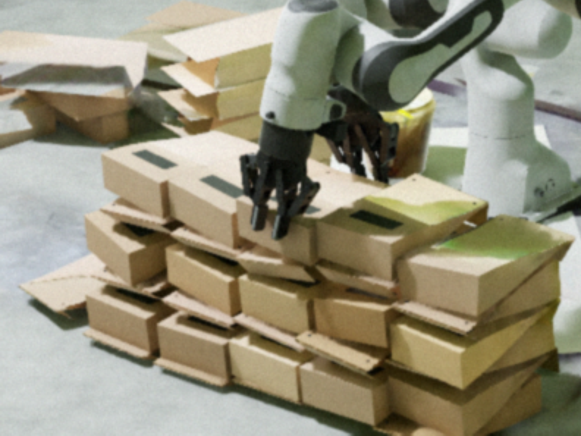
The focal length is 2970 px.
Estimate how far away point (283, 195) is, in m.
4.165
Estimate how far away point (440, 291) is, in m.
4.099
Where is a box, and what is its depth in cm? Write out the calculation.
Position in the image: (483, 278)
Endpoints: (405, 298), (567, 233)
Apparent size = √((567 − 405)² + (298 − 233)²) = 175 px
Real size ≈ 25.9 cm
Depth = focal length × real size ÷ apparent size = 2970 × 25.9 ÷ 175 = 439.6 cm
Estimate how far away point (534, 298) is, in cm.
418.9
